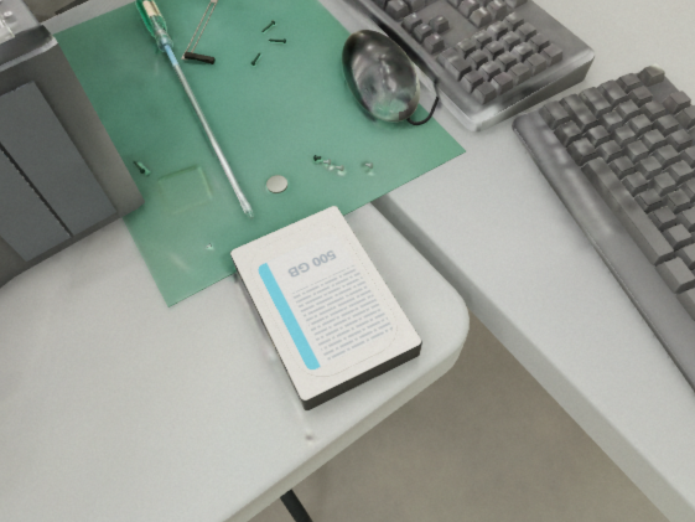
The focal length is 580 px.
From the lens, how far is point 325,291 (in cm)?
45.6

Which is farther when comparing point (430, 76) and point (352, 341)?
point (430, 76)

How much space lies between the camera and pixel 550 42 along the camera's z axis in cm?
58.9

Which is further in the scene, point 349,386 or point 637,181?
point 637,181

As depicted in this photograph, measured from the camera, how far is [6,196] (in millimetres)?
437

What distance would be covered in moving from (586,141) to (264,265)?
0.998 feet

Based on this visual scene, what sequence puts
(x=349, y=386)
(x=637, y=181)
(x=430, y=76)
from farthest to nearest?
(x=430, y=76), (x=637, y=181), (x=349, y=386)

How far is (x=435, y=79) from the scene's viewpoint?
1.928 feet

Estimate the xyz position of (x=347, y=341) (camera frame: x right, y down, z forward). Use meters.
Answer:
(-0.001, 0.061, 0.433)

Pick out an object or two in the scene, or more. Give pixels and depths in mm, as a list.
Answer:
- black computer mouse (384, 94): 564 mm
- hard drive (305, 308): 449 mm
- long green-handled screwdriver (152, 19): 645 mm

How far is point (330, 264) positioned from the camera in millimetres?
469

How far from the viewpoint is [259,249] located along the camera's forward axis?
47.9 cm

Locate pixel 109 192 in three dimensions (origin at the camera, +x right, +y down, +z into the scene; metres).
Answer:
(-0.208, -0.059, 0.501)

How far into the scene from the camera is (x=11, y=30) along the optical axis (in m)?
0.395

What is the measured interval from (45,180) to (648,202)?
0.486m

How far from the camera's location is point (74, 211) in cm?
48.8

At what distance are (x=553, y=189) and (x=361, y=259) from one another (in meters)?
0.192

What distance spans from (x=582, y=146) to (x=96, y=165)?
1.368 ft
